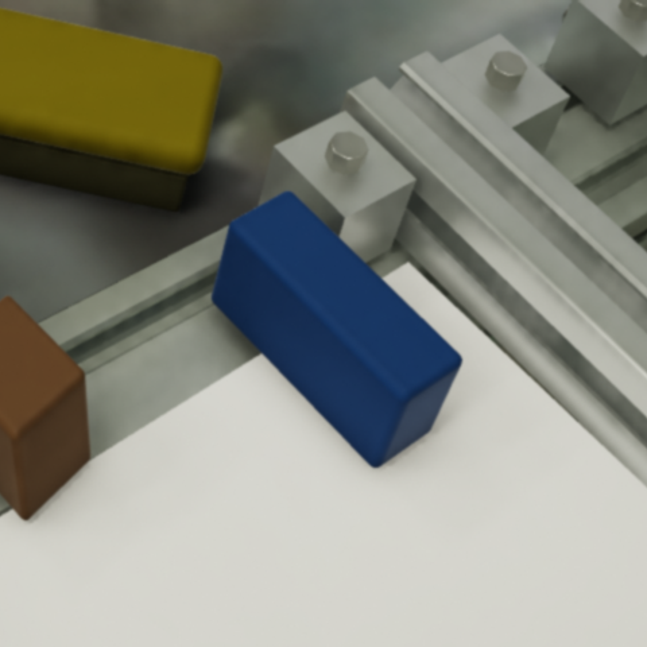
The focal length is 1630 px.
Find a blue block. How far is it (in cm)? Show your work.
Pixel: (328, 347)
Opposite edges: (229, 223), (432, 427)
Span in pixels = sqrt((432 - 229)^2 + (427 - 223)^2) = 288 px
Real span ≈ 6.6 cm
Depth = focal length * real span / span in pixels = 1630 * 6.6 / 288 = 37.4 cm
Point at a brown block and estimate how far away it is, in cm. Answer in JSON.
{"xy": [6, 379], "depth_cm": 34.0}
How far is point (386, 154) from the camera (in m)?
0.40
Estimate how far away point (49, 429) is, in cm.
34.0
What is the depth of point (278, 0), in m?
0.47
